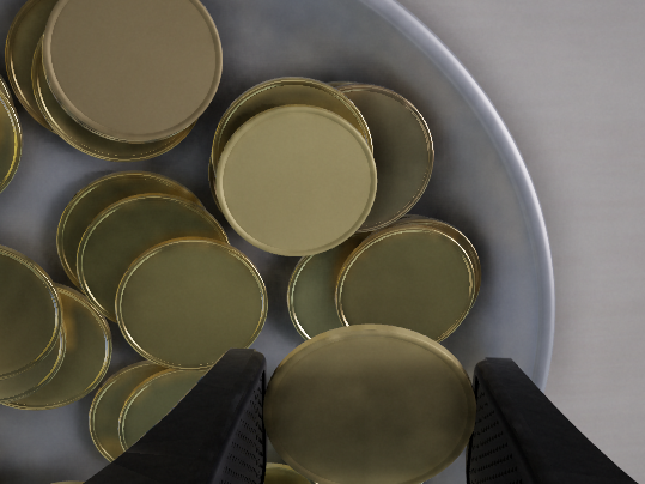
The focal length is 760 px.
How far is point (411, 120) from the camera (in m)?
0.164
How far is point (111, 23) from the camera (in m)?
0.146
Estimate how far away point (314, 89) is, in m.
0.155
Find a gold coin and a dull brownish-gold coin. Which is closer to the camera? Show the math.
Gold coin: at (361, 395), depth ≈ 11.9 cm
Dull brownish-gold coin: at (138, 66), depth ≈ 15.0 cm
Comparison: 11.9 < 15.0
Closer: gold coin
